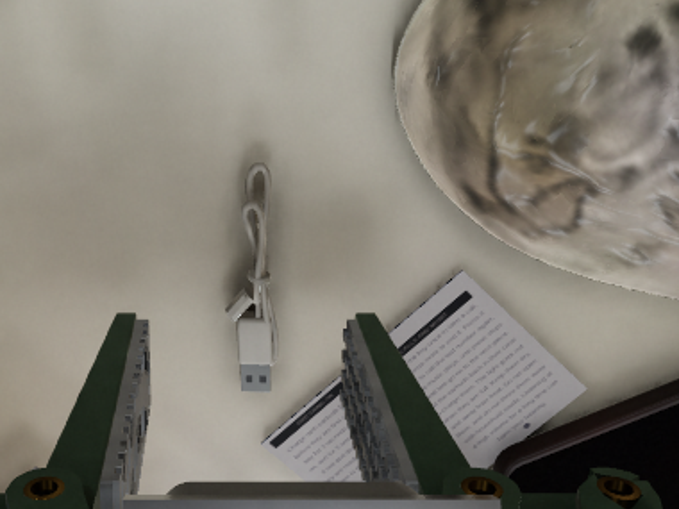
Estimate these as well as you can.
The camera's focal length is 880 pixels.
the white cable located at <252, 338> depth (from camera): 26.3 cm
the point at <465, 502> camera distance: 6.5 cm
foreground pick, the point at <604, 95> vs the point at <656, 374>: the point at <604, 95>
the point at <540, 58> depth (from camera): 22.1 cm
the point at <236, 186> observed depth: 25.6 cm
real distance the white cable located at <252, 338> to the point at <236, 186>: 4.6 cm
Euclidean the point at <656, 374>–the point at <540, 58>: 12.3 cm
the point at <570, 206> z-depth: 23.9 cm
